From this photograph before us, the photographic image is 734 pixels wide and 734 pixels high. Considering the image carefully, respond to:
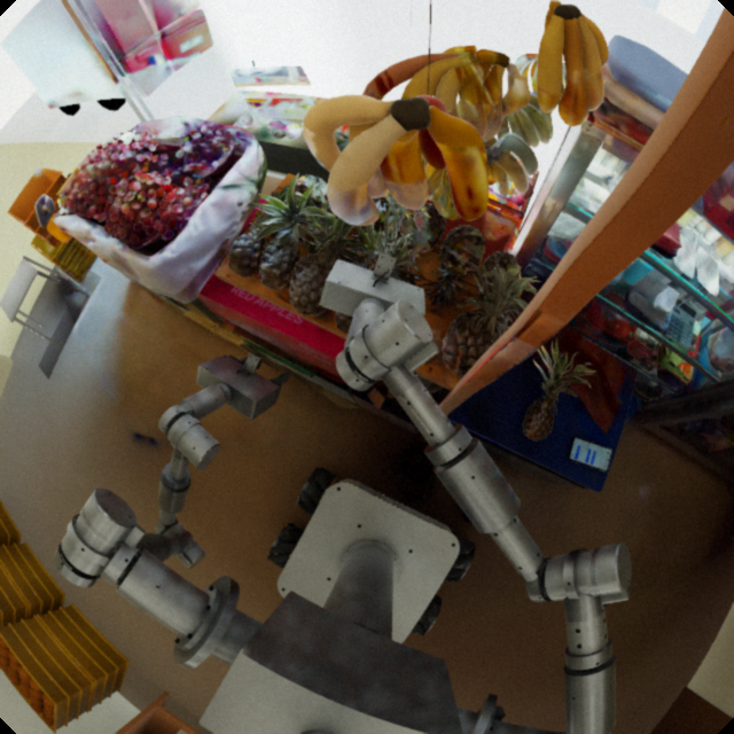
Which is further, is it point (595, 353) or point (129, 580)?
point (595, 353)

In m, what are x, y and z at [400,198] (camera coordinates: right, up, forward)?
(0.041, 0.201, 0.385)

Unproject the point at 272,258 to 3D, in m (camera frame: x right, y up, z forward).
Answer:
(-0.183, 0.209, 0.637)

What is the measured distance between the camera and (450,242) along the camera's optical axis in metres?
0.645

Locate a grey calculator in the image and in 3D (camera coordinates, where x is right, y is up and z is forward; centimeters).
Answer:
[684, 333], at (104.6, 11.2, 81.6)

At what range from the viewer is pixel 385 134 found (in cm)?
25.0

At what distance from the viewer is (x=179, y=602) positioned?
34.3cm

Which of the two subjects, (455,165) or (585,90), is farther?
(585,90)

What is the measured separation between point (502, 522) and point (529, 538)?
0.195 ft

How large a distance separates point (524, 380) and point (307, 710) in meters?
1.016

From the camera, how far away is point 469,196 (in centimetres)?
32.7

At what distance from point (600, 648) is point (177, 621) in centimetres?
52.7

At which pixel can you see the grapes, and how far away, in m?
(162,184), 0.664 m

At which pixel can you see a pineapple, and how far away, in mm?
(381, 247), 602 mm

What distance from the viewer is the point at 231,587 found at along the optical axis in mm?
390

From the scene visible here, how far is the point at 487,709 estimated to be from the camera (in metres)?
0.301

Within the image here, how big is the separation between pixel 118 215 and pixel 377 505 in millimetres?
1085

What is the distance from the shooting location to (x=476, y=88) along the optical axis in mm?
416

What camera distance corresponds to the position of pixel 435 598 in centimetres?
111.4

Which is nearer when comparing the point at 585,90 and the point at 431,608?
the point at 585,90
